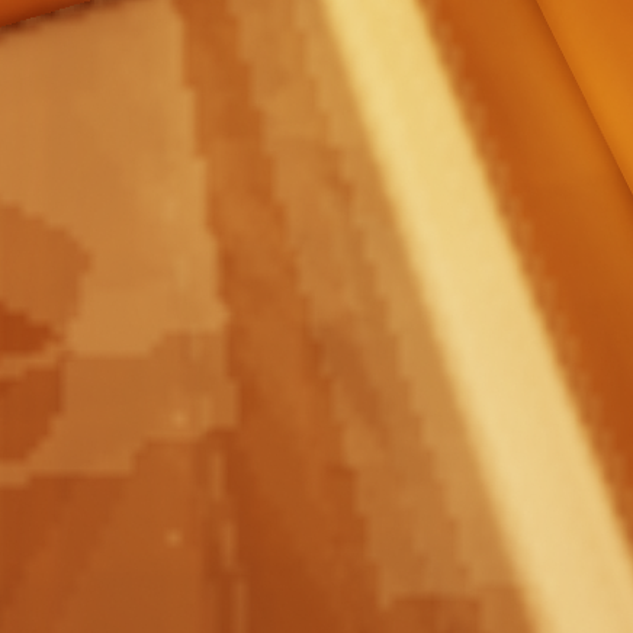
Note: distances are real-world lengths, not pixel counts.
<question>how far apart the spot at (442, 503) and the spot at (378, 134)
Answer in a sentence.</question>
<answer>The Euclidean distance from the spot at (442, 503) to the spot at (378, 134) measures 2.6 in.</answer>
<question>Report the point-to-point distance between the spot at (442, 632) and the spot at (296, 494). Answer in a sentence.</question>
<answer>The spot at (296, 494) lies at a distance from the spot at (442, 632) of about 1.1 in.</answer>
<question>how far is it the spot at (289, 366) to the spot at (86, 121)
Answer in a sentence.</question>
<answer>Measured point to point, the spot at (289, 366) and the spot at (86, 121) are 2.8 in apart.</answer>
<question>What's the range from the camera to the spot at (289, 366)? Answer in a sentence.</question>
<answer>In camera coordinates, the spot at (289, 366) has a depth of 3.8 in.</answer>
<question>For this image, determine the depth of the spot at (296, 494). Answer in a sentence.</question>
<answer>From the viewpoint of this photo, the spot at (296, 494) is 3.7 in away.</answer>
